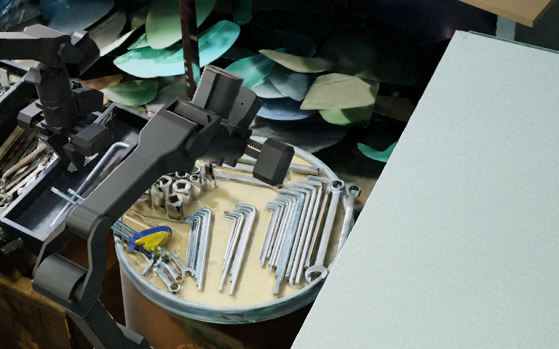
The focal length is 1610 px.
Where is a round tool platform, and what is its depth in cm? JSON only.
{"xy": [221, 310], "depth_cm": 253.6}
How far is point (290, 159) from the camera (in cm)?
229.9
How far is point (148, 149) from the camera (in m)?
2.141
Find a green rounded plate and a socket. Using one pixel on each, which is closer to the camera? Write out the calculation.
Green rounded plate: pixel (128, 90), depth ≈ 317.7 cm
Socket: pixel (174, 198), depth ≈ 268.1 cm
Depths: 268.1 < 317.7
Closer: socket
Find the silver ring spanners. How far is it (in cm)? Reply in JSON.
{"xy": [355, 195], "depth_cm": 270.4}
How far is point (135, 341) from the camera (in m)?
2.282
